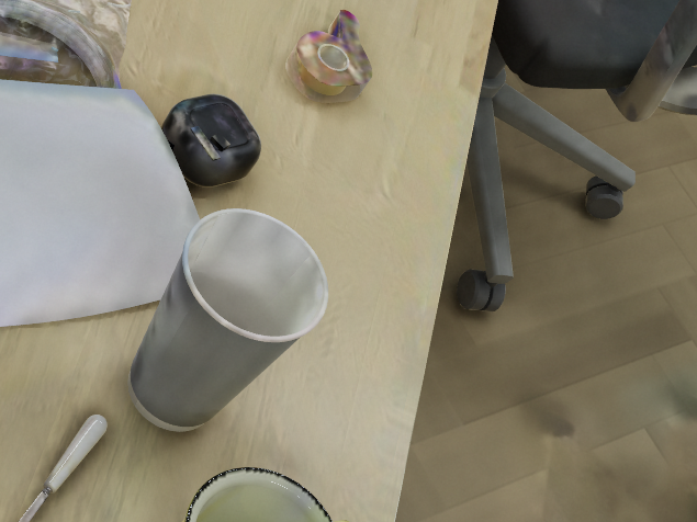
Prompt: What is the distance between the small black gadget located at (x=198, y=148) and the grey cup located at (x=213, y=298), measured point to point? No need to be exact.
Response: 15 cm.

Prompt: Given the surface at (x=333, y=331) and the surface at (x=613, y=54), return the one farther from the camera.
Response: The surface at (x=613, y=54).

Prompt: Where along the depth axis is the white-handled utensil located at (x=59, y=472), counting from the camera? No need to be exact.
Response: 95 cm.

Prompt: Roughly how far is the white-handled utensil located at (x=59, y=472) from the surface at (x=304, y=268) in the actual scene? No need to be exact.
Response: 19 cm.

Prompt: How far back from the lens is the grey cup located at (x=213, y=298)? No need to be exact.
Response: 101 cm.

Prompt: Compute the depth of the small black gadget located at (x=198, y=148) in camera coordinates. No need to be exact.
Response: 112 cm.

